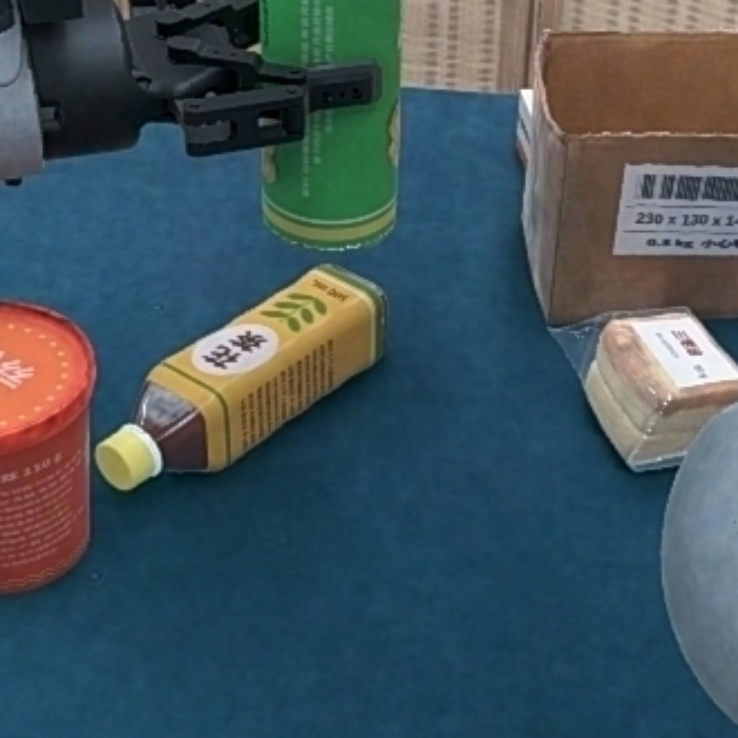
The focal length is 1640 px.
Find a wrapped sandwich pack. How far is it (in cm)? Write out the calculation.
Pixel: (672, 354)
Opposite edges: (592, 410), (708, 333)
Size in pixels = sqrt((708 - 592)^2 + (410 - 333)^2) = 139 px
Actual size ≈ 8.6 cm
Depth = focal length * actual size / size in pixels = 1640 * 8.6 / 139 = 101.5 cm
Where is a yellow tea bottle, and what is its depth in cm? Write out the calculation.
Pixel: (200, 419)
Opposite edges: (226, 326), (291, 418)
Size in pixels = sqrt((291 - 226)^2 + (418 - 326)^2) = 113 px
Actual size ≈ 6.7 cm
Depth = focal length * actual size / size in pixels = 1640 * 6.7 / 113 = 97.2 cm
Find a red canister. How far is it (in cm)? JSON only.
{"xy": [7, 504], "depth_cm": 83.4}
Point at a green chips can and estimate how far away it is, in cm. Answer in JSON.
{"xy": [309, 19], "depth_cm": 79.3}
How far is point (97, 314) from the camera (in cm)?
107.5
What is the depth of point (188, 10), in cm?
82.6
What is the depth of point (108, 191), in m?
1.187
